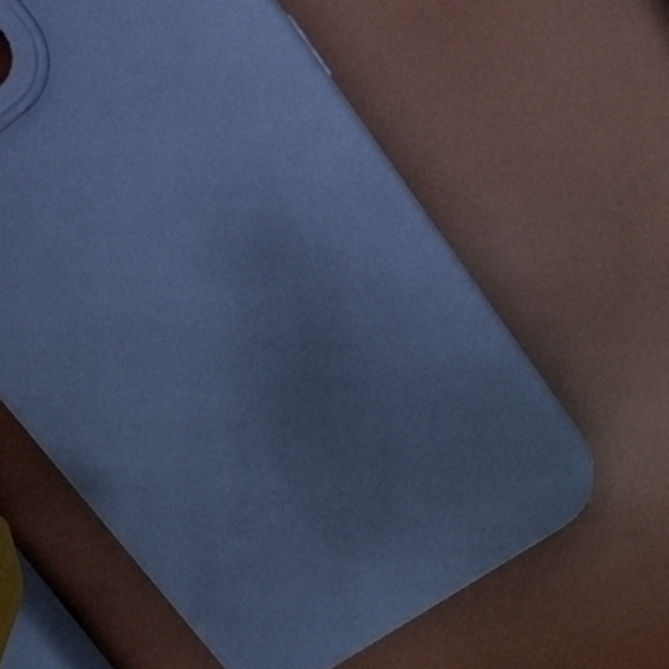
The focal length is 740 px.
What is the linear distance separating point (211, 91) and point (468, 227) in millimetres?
46

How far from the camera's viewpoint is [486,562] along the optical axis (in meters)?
0.123

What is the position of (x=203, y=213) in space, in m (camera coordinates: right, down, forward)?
(-0.020, -0.019, 0.110)

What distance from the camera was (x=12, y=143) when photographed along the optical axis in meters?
0.109

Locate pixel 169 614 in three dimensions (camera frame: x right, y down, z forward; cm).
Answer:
(-3.1, 5.2, 14.0)

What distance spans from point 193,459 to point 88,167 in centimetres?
4.8

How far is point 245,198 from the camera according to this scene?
10.9cm

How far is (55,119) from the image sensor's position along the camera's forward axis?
0.354ft

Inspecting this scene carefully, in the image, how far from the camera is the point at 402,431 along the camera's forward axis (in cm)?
11.8

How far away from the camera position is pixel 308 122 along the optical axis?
106mm

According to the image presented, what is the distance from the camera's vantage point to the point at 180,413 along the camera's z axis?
0.389ft

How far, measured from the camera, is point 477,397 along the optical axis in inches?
4.56
